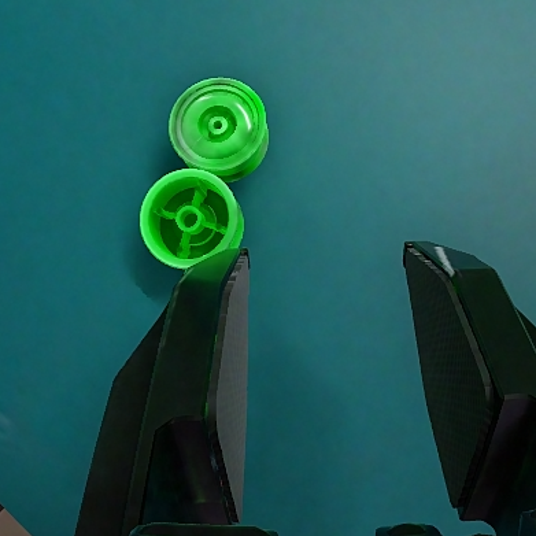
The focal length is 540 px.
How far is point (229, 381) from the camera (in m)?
0.072
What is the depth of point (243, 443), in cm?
8.4
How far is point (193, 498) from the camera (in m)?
0.065
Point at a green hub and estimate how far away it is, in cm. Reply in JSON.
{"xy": [207, 222], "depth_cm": 13.9}
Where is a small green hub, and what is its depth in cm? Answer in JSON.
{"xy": [224, 108], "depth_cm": 14.2}
